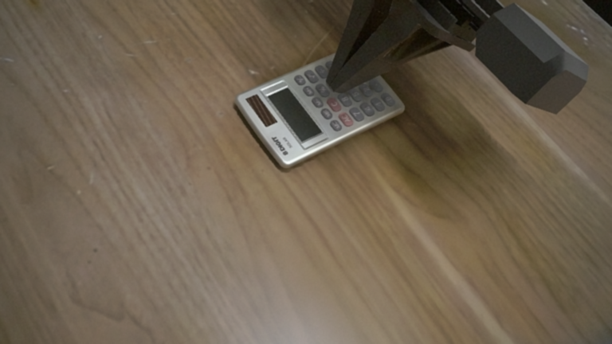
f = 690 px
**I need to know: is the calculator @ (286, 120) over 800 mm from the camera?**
no

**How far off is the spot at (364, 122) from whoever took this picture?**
397 mm

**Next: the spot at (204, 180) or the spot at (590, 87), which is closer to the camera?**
the spot at (204, 180)

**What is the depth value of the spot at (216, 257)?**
349 mm

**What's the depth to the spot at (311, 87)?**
405 mm

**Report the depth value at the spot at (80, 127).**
383 mm

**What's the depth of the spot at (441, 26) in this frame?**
337 mm

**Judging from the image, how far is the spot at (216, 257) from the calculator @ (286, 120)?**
92 mm

